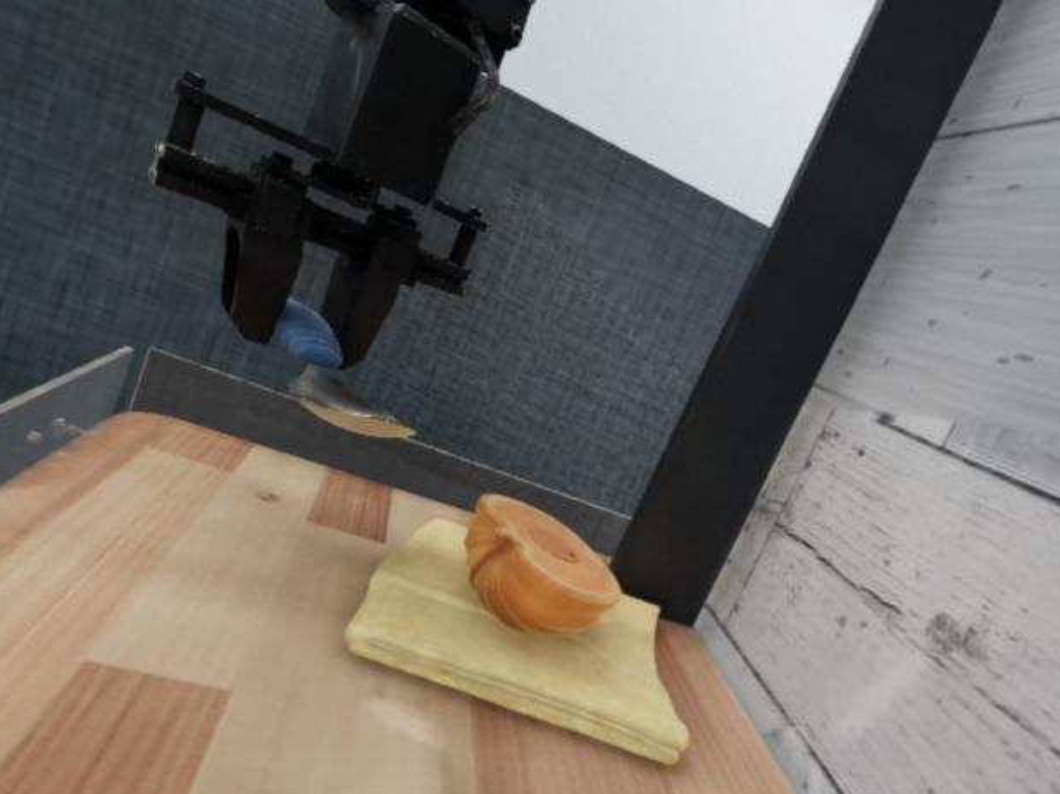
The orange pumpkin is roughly 5.4 cm across.
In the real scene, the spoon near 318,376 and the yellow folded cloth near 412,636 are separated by 8.2 cm, point to point.
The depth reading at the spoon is 22.3 cm.
